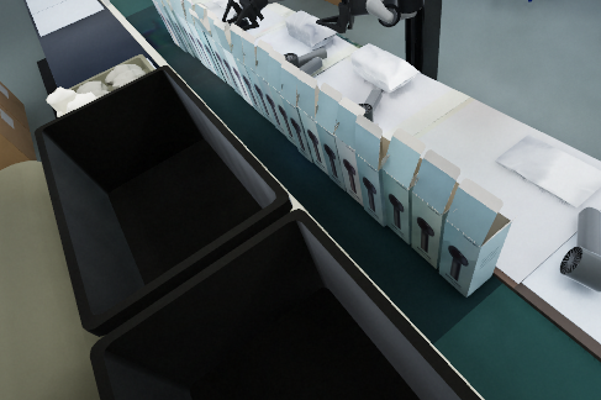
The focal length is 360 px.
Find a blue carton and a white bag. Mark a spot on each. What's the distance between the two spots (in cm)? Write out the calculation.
Blue carton: at (240, 61), depth ≈ 97.3 cm
White bag: at (559, 180), depth ≈ 74.5 cm
Gap in the image plane ≈ 80.0 cm
Depth gap = 97.3 - 74.5 = 22.8 cm
Straight-line distance = √(gap in the image plane² + depth gap²) = √(80.0² + 22.8²) = 83.2 cm
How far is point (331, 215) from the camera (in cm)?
82.9
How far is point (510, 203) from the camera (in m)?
0.748
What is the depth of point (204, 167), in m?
0.971
